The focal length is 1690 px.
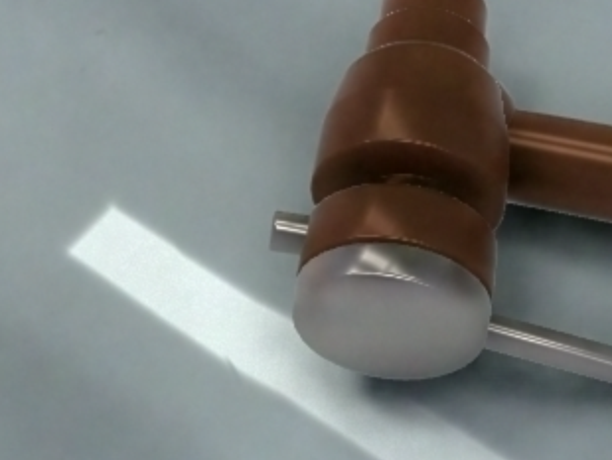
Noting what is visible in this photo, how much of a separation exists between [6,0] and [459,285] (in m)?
0.141

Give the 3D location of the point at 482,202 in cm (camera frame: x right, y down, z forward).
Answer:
(3.0, -0.5, 28.8)

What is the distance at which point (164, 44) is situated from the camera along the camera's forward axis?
1.141 ft

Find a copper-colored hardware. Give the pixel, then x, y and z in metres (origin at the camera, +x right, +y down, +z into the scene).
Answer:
(389,147), at (0.014, -0.014, 0.279)

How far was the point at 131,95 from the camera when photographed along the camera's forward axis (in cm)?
34.1

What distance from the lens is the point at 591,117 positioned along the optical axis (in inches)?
12.50

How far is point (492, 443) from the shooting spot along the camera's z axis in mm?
283

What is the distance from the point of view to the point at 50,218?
0.328 m

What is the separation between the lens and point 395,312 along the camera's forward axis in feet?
0.880

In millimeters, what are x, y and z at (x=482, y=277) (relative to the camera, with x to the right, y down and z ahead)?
(29, 8, 274)

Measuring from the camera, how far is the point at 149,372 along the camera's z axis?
0.998 feet

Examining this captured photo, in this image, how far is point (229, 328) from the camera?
0.306m
